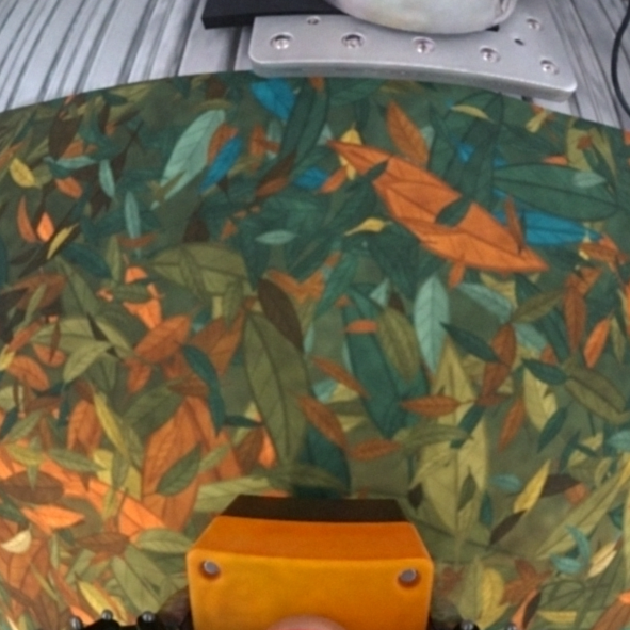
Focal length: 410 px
By my estimate, the surface at (186, 440) is 199 millimetres from the camera.
The surface at (619, 543) and the surface at (186, 440) sit about 272 millimetres from each other.
The distance from the surface at (271, 391) to the surface at (522, 161) is 198 millimetres.
The straight-line distance between the surface at (458, 144) and the surface at (458, 18) is 86 millimetres.
Looking through the camera, the surface at (458, 18) is about 193 millimetres away.
The surface at (522, 161) sits 212 millimetres from the camera.
The scene depth at the surface at (271, 391) is 201 millimetres.
The camera's distance to the surface at (619, 543) comes out to 177 millimetres.
